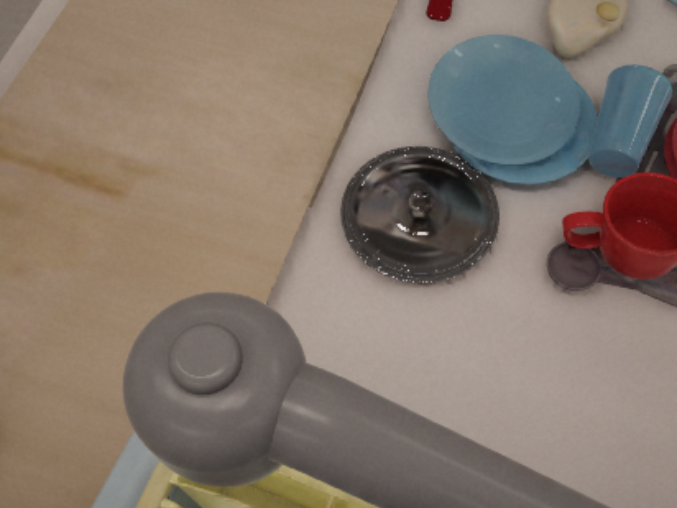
Teleop here, how wide is the blue plate at x=531, y=92 so I can set the jaws? In metres, please. Answer: 0.099 m
What's the silver pot lid's width? In metres, please. Answer: 0.097 m
The blue cup at x=638, y=91, length end to end? In metres, please. Answer: 0.070 m
Does the blue cup at x=638, y=91 measure less than 0.07 m from side to side? Yes or no? Answer: yes
Range to the blue cup at x=638, y=91? In metres, please. Answer: 0.484 m
Measure how far the blue cup at x=638, y=91 and the blue plate at x=531, y=92 are from each other. In metres, please. Answer: 0.070 m
